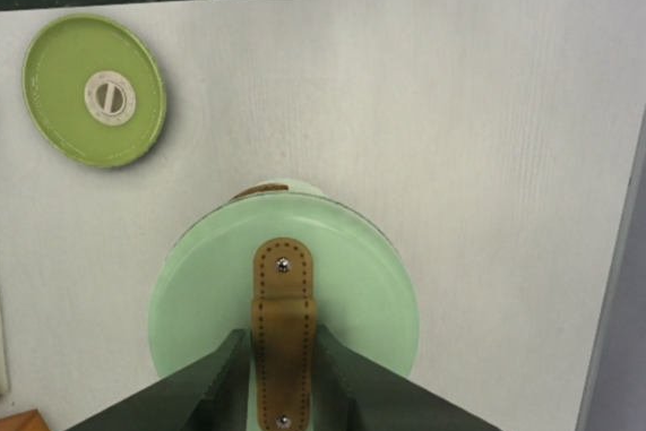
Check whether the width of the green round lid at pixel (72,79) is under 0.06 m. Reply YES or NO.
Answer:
NO
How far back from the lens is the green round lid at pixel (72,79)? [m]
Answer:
0.28
